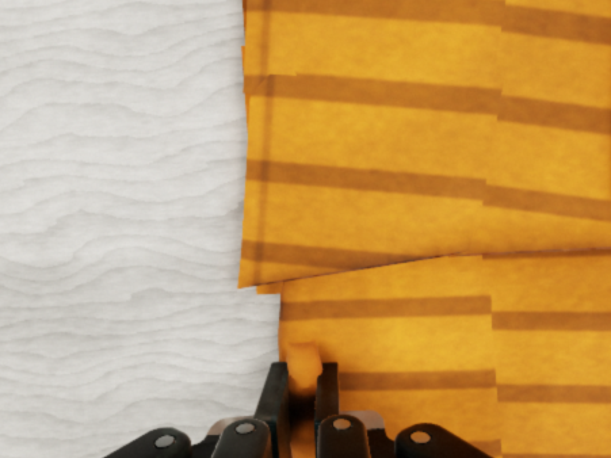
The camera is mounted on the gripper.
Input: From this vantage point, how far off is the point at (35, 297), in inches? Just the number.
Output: 6.6
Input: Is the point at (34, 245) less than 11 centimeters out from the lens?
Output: no
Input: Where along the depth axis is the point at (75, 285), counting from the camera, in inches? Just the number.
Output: 6.5
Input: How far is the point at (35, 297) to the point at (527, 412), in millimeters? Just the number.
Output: 177
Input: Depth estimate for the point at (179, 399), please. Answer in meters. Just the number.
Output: 0.170
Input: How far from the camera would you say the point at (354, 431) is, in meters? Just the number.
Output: 0.110
